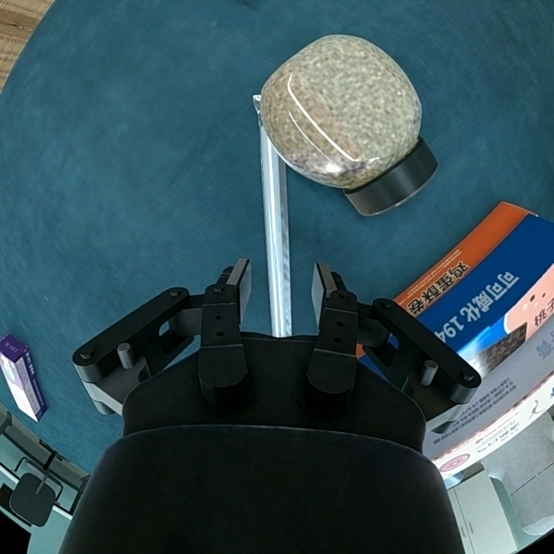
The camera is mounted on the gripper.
Q1. What is the remaining forward travel for the fingers to reach point (494, 245)? Give it in m. Roughly is fine.
A1. 0.03

Q2. From the jaws, how far left or right is point (426, 146)? Give it in m. Roughly is fine.
A2. right: 0.08

Q3. how far is the purple toothpaste box at (14, 357) away from the gripper tips
Give it in m. Roughly is fine.
A3. 0.44

